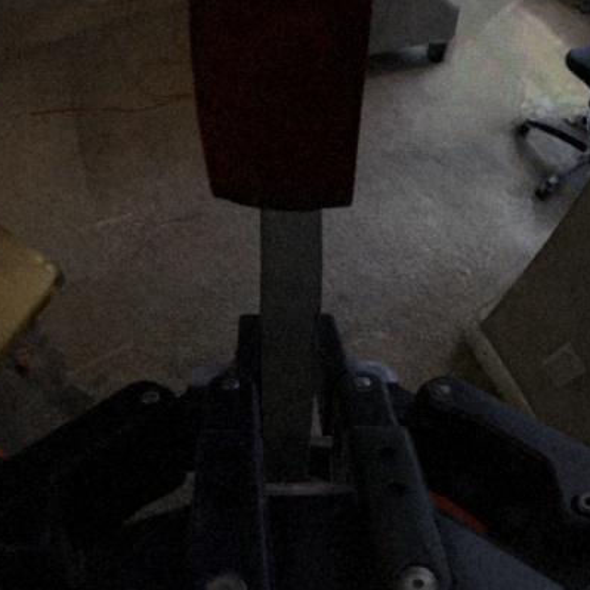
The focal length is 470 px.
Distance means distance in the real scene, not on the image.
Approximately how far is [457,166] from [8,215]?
5.476 ft

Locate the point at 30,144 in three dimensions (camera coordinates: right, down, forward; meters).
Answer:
(-1.084, -0.590, 1.630)

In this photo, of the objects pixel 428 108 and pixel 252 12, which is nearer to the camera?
pixel 252 12

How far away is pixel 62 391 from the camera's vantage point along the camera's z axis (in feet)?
3.62

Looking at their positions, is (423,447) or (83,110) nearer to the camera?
(423,447)

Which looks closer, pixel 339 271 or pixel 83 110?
pixel 339 271

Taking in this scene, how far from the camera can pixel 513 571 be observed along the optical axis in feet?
0.20

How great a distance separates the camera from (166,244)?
142.7 centimetres

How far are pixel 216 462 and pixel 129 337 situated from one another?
1.28 metres

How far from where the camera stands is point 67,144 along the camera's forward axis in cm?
163.0

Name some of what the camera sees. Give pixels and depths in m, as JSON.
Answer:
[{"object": "utensil", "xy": [262, 139], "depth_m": 0.096}]

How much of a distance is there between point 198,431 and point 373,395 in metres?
0.04

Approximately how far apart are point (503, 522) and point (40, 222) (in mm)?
1670

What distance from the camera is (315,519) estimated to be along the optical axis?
74mm

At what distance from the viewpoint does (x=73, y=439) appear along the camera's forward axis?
0.08 metres

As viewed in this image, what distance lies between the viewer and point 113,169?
157.1 centimetres

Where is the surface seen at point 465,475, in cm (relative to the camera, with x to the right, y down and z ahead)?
(4.3, 4.6, 10.8)

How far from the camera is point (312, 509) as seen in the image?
0.08m
